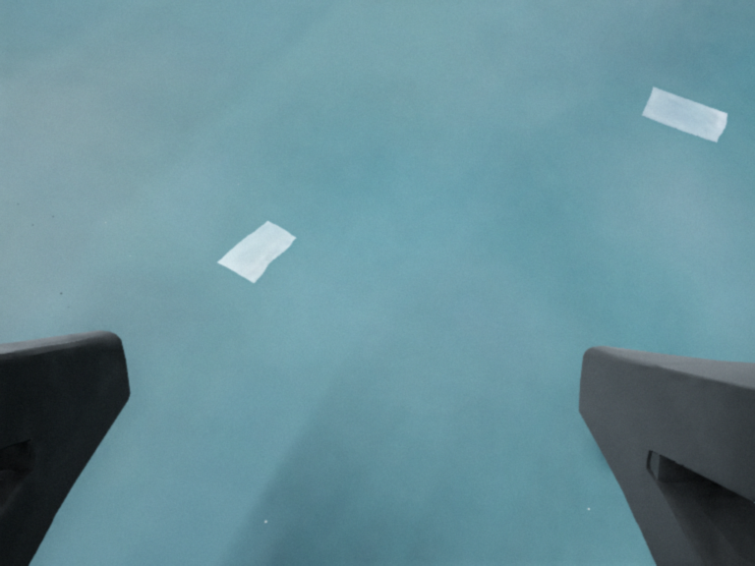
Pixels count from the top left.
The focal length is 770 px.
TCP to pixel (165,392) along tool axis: 1.5 inches.
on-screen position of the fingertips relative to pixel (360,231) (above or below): Below.
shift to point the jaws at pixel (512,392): Right 1.4 inches, then down 1.4 inches.
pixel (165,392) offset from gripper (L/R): Left 1.6 inches.
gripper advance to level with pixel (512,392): 2.1 inches.
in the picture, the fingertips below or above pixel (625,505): Above.
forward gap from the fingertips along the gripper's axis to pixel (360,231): 3.4 inches.
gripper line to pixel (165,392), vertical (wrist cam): Down 1.1 inches.
